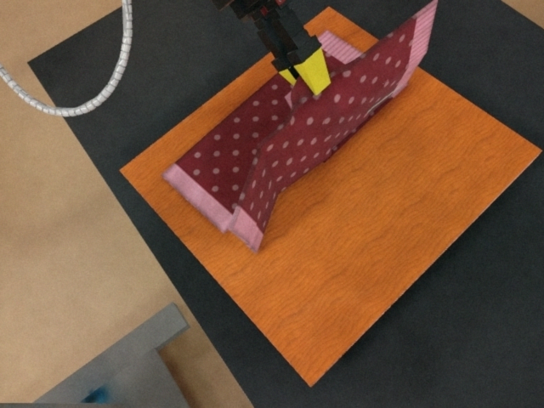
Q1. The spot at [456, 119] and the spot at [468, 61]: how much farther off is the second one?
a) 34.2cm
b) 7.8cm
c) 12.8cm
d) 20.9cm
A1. c

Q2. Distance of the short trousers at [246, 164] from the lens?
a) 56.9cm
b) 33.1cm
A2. a

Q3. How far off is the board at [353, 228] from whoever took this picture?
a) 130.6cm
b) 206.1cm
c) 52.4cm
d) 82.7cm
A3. c

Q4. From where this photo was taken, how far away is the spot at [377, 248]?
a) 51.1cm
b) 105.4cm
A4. a

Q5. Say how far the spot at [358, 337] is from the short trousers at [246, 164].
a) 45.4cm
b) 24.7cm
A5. b

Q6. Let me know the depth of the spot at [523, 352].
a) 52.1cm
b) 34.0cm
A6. a

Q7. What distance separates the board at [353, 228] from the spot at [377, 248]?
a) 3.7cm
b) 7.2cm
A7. a

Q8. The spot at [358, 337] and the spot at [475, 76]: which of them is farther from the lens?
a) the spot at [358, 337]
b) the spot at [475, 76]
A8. b

